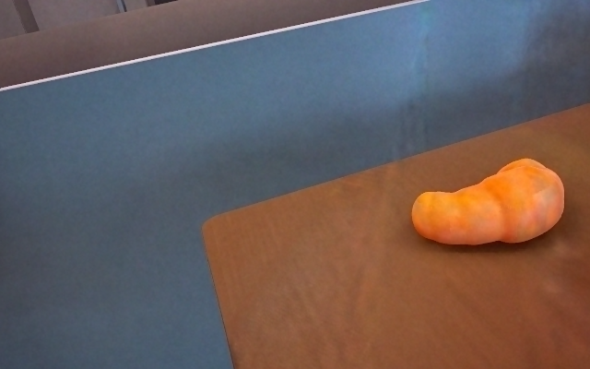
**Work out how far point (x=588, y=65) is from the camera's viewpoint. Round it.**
roughly 43 centimetres

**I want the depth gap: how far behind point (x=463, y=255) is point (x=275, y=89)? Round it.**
roughly 24 centimetres

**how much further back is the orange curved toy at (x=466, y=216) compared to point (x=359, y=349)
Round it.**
roughly 3 centimetres

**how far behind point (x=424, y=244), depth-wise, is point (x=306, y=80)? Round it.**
roughly 22 centimetres

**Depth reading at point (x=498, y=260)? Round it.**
roughly 20 centimetres

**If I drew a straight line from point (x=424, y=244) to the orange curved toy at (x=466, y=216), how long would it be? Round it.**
roughly 2 centimetres

